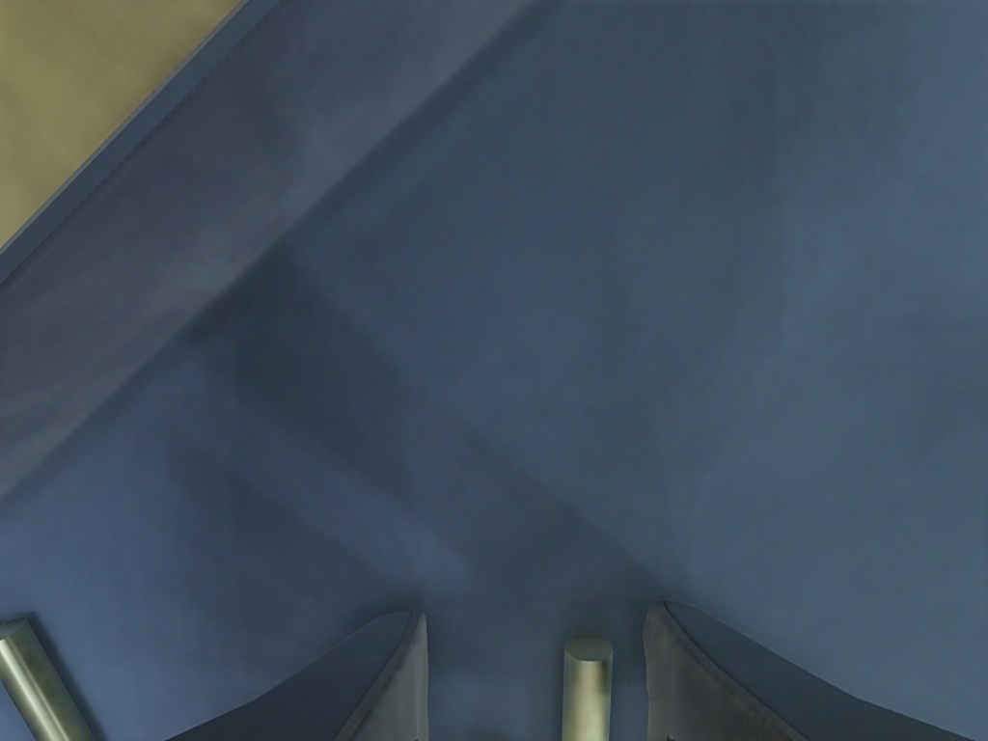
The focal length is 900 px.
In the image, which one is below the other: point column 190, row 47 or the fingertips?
the fingertips
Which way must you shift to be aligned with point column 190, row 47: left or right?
left
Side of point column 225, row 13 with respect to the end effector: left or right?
left
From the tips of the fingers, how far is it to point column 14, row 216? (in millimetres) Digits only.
71
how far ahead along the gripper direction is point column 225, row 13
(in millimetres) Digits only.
6
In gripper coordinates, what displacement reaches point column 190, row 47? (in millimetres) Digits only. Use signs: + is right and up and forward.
[-34, 63, 7]
